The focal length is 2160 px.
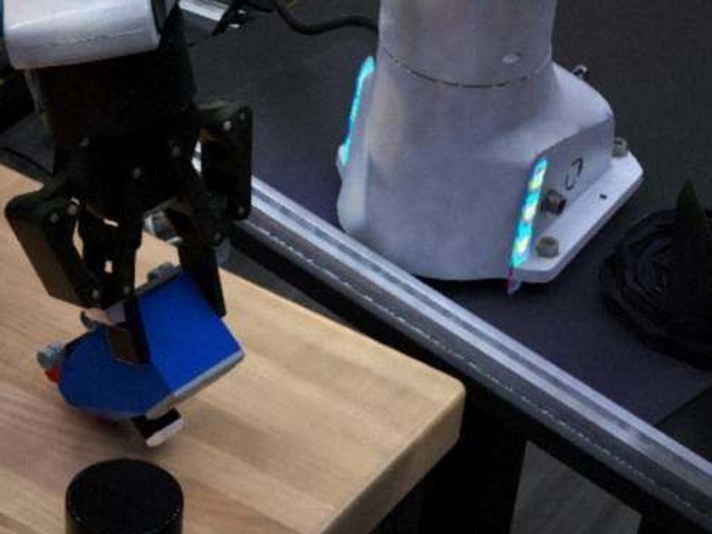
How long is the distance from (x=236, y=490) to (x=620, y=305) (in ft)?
1.288

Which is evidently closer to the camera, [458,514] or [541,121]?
[541,121]

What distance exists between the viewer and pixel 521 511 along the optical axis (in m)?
2.595

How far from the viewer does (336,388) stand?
1.173m

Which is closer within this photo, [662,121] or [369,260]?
[369,260]

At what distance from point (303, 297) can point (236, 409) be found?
1748mm

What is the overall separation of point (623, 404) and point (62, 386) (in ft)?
1.283

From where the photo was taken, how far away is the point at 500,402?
4.416ft

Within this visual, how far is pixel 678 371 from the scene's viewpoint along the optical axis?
1372mm

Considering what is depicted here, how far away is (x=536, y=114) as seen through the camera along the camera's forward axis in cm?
137.7

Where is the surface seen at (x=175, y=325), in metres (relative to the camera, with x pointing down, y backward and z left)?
(0.029, -1.062, 0.088)

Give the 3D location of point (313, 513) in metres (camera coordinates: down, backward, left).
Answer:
(0.124, -1.093, 0.021)

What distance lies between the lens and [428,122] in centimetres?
135.6

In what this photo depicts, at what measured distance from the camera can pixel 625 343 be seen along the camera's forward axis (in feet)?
4.562

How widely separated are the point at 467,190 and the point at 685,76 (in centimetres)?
37.2

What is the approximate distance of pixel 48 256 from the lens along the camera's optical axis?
3.256 ft

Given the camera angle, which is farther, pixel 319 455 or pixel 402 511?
pixel 402 511
